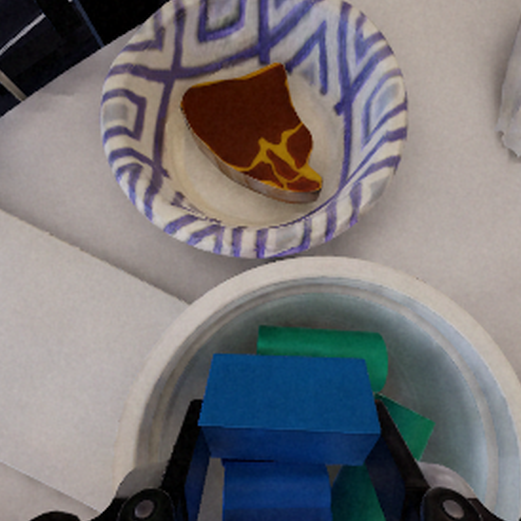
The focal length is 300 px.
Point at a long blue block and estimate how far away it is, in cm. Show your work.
Location: (276, 428)
Edges: (201, 406), (376, 412)
Size in the image = sqrt((376 - 201)^2 + (412 - 406)^2) = 175 px
Physical size: about 5.8 cm
Depth = focal length * physical size / size in the image = 300 * 5.8 / 175 = 9.9 cm
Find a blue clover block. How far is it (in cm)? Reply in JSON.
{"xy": [259, 514], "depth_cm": 10.5}
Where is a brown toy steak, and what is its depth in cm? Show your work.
Location: (234, 120)
Edges: (231, 77), (271, 197)
Size in the image = sqrt((271 - 231)^2 + (197 - 77)^2) = 126 px
Physical size: about 7.2 cm
Depth = focal length * physical size / size in the image = 300 * 7.2 / 126 = 17.1 cm
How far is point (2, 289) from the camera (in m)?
0.162
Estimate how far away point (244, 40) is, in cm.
17.2
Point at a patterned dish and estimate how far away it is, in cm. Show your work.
Location: (137, 96)
Edges: (101, 116), (408, 116)
Size in the image = 408 - 101 = 307 px
Physical size: about 14.8 cm
Depth = focal length * physical size / size in the image = 300 * 14.8 / 307 = 14.5 cm
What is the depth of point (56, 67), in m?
0.998
